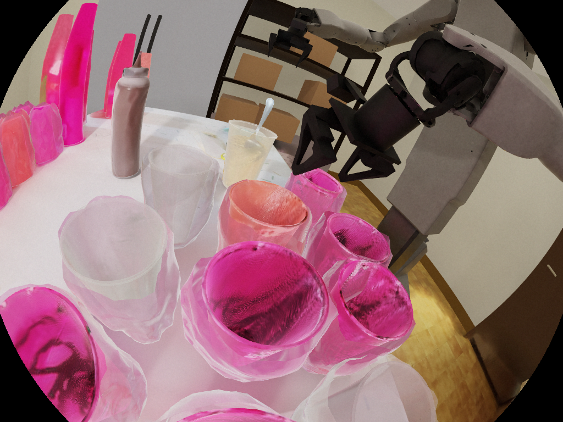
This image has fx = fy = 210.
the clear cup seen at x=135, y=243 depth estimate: 13.9 centimeters
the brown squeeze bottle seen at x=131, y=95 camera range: 22.6 centimeters
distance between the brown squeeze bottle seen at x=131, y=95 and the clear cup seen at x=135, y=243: 25.1 centimeters
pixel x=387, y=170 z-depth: 24.6 centimeters
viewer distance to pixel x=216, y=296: 13.7 centimeters
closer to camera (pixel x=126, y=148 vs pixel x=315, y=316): Pixel x=315, y=316
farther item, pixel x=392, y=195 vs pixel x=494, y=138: Pixel x=392, y=195
